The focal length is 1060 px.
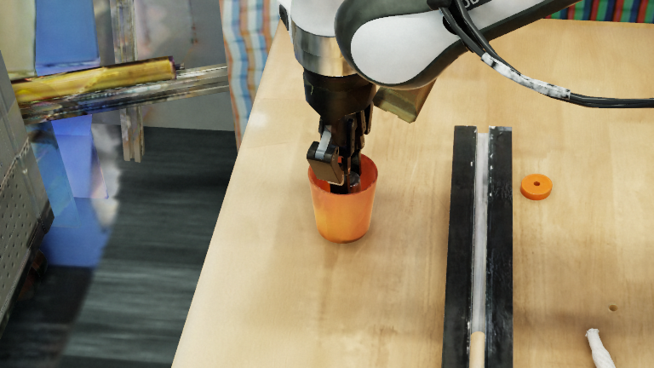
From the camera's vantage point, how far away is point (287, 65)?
1450mm

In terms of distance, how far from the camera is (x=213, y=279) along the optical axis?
3.850ft

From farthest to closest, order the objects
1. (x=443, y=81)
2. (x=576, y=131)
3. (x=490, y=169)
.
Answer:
(x=443, y=81), (x=576, y=131), (x=490, y=169)

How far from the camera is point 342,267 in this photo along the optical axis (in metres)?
1.177

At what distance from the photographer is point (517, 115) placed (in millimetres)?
1351

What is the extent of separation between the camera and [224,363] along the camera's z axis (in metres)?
1.090

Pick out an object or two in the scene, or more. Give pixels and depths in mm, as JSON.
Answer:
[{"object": "white string", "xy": [600, 356], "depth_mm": 1055}, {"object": "long black slab", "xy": [472, 276], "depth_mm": 1089}, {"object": "wooden mallet", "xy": [475, 341], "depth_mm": 1019}]

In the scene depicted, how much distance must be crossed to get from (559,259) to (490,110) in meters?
0.264

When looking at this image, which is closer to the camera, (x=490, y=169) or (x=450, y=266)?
(x=450, y=266)

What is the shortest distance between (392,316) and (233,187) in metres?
0.274

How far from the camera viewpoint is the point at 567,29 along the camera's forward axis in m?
1.479

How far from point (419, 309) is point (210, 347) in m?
0.224

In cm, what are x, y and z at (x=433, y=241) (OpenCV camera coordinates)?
(12.0, 6.5, 120.0)

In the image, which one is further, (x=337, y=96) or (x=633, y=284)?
(x=633, y=284)

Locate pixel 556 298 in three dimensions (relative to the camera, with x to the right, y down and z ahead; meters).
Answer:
(0.245, 0.122, 1.132)

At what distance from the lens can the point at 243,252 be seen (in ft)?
3.941

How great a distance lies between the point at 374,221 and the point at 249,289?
17.0 centimetres

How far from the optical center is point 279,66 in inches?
57.05
